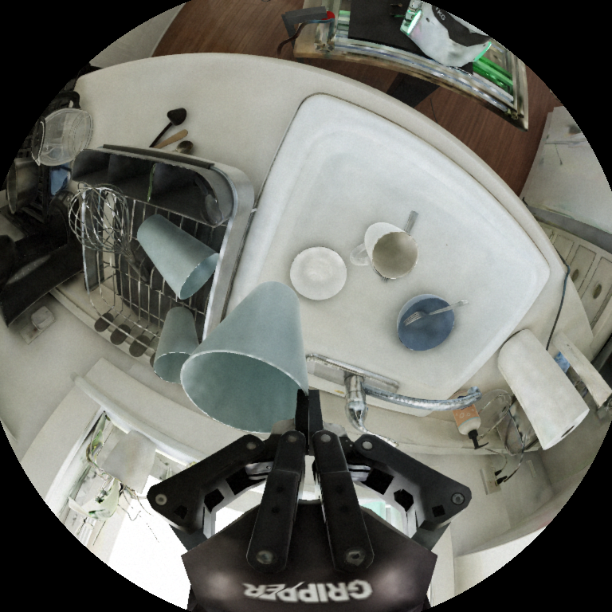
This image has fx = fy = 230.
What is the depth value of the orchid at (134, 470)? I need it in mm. 225 mm.
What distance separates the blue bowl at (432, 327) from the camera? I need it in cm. 60.5 cm.
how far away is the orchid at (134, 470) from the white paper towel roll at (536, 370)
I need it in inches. 31.7 in.
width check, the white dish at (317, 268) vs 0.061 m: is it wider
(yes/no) Yes.
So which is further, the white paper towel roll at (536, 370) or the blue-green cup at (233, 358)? The white paper towel roll.
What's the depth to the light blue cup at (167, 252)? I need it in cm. 26.2 cm.
